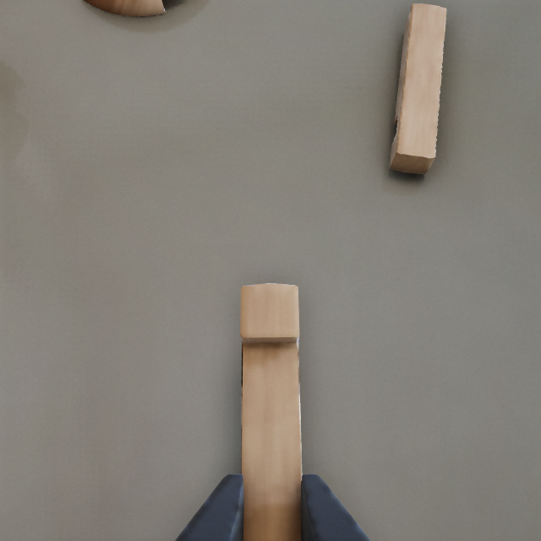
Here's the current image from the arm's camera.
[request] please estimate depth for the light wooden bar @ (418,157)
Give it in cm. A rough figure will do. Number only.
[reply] 16
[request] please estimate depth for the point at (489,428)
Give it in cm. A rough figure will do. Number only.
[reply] 14
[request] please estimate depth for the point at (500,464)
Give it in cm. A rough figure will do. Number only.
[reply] 14
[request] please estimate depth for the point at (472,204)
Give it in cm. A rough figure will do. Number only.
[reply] 16
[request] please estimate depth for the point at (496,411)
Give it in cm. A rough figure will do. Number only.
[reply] 14
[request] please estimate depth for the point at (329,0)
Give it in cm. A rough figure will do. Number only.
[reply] 19
